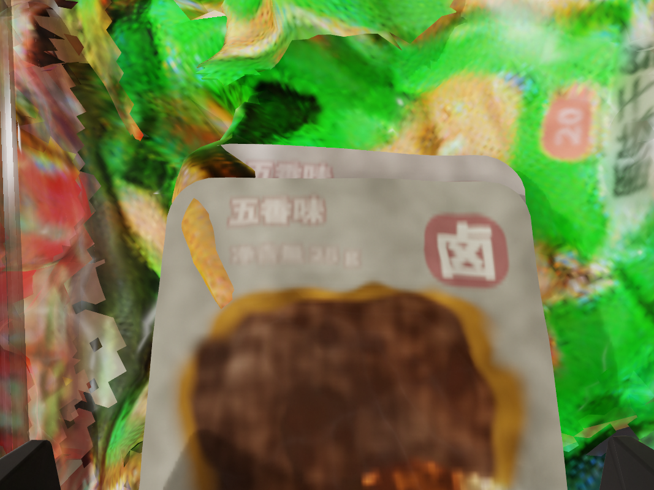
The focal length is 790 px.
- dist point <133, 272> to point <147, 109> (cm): 4
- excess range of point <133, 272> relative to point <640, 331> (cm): 3
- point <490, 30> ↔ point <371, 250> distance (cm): 8
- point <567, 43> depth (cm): 20
